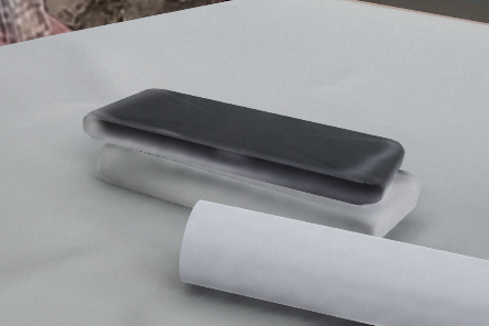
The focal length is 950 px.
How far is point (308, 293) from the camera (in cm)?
35.9
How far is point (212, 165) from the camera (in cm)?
45.7
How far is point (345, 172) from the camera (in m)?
0.45
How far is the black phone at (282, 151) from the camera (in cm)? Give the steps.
Physical size ≈ 15.7 cm
Endpoints: (95, 110), (395, 176)
Apparent size = √((395 − 95)² + (176 − 110)²) = 307 px
Depth = focal length × physical size ÷ apparent size = 950 × 15.7 ÷ 307 = 48.6 cm
